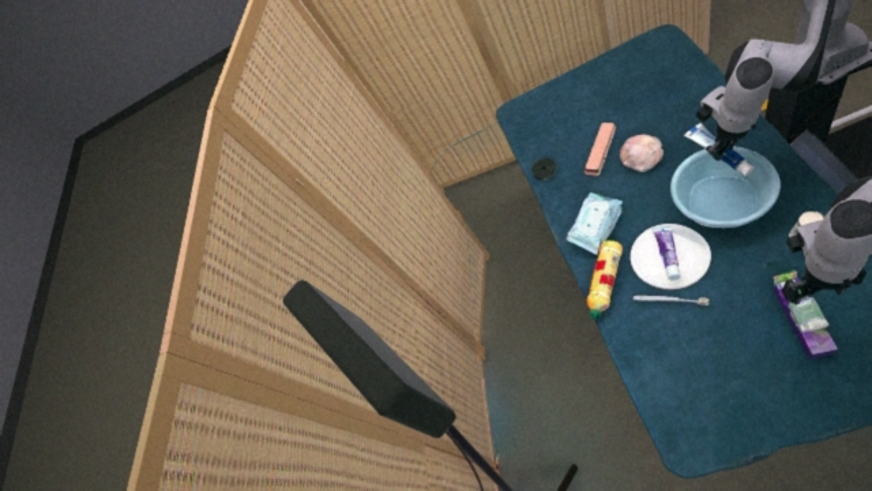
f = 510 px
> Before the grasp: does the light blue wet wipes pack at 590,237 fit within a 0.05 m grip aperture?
no
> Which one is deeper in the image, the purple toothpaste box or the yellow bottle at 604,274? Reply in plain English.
Comparing how far the yellow bottle at 604,274 and the purple toothpaste box are from the camera, the farther is the yellow bottle.
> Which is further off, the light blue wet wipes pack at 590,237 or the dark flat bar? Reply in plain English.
Depth comparison of the light blue wet wipes pack at 590,237 and the dark flat bar: the farther is the light blue wet wipes pack.
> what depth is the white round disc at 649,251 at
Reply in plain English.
The estimated depth of the white round disc at 649,251 from the camera is 1.48 m.
